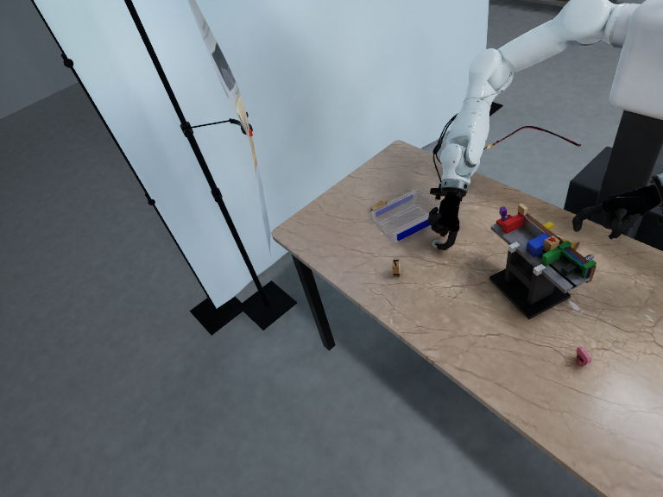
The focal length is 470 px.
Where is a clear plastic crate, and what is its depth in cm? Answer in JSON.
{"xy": [412, 209], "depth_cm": 158.9}
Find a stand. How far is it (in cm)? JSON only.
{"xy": [543, 296], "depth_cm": 123.6}
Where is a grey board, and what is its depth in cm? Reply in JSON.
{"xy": [521, 235], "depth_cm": 123.5}
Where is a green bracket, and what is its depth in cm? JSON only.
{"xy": [555, 254], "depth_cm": 113.8}
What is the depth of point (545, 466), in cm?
165.2
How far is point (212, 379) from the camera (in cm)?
214.2
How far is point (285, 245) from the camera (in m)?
1.582
